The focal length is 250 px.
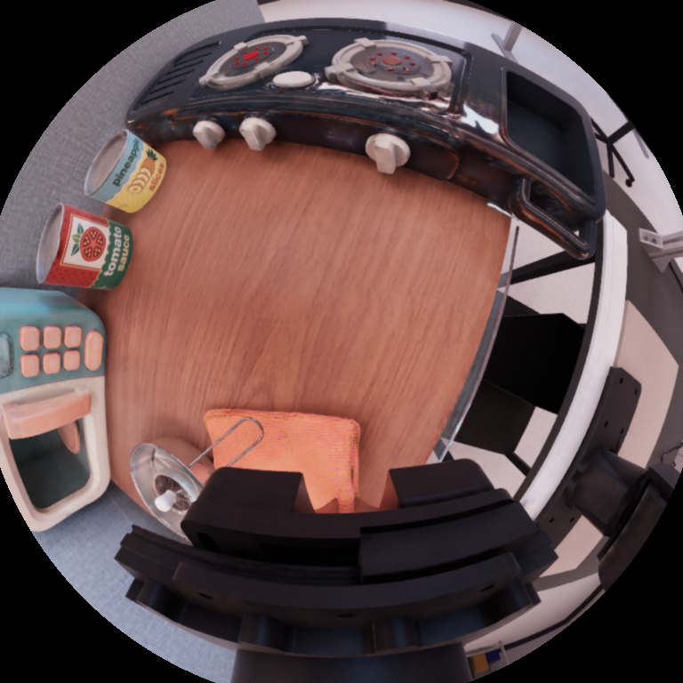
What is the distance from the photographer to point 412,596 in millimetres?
18

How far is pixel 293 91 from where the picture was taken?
3.79 inches

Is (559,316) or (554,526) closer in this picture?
(554,526)

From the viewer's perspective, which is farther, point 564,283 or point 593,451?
point 564,283

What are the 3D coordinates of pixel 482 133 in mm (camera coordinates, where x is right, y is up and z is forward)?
(77, 114, 88)

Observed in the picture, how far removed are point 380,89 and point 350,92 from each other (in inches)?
0.73

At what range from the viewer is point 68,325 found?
11.9 cm

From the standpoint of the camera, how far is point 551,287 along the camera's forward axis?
77.2 cm

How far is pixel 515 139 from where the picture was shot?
11.2 cm

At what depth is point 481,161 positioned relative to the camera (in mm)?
99

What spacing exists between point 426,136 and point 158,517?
0.349 metres

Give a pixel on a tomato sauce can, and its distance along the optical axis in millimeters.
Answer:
[90, 237], 111 millimeters

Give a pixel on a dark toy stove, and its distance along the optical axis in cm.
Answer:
(315, 89), 9.9 cm

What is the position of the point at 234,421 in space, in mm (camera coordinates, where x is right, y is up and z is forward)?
(-71, -52, 150)

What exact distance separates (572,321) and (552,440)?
1.011 ft

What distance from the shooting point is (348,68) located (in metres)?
0.089

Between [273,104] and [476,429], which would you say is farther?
[476,429]

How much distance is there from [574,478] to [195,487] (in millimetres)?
316

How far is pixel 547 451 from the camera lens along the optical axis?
0.145 m
